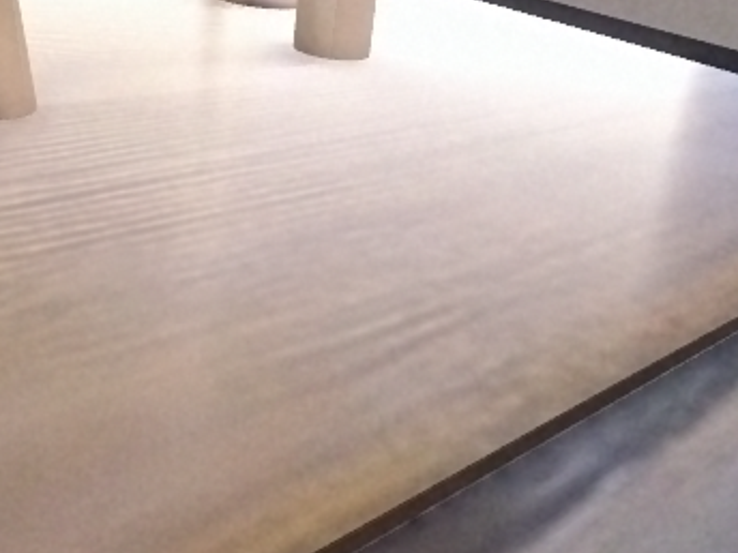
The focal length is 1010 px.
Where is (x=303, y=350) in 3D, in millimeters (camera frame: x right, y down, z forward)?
(-11, 12, 168)

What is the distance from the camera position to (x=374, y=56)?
0.378 meters

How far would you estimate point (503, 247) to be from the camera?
0.220 m

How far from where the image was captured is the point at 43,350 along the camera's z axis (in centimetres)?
15.7

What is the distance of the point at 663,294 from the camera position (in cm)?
20.8

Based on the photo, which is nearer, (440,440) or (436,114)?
(440,440)

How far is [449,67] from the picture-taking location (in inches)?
14.91

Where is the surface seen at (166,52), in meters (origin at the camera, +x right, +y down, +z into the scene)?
(-0.068, -0.076, 0.340)

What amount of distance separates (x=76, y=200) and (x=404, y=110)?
12.9 cm

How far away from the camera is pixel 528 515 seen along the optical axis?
0.459ft

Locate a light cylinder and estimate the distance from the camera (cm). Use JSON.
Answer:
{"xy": [335, 31], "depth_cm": 35.9}

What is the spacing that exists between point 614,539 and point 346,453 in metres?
0.038

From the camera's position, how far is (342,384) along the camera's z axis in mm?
159

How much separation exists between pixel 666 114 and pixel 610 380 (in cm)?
21.0

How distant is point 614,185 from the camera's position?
272 mm

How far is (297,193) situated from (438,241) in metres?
0.037

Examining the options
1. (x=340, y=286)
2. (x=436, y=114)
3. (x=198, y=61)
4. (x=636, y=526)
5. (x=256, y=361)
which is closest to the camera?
(x=636, y=526)

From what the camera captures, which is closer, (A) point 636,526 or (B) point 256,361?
(A) point 636,526
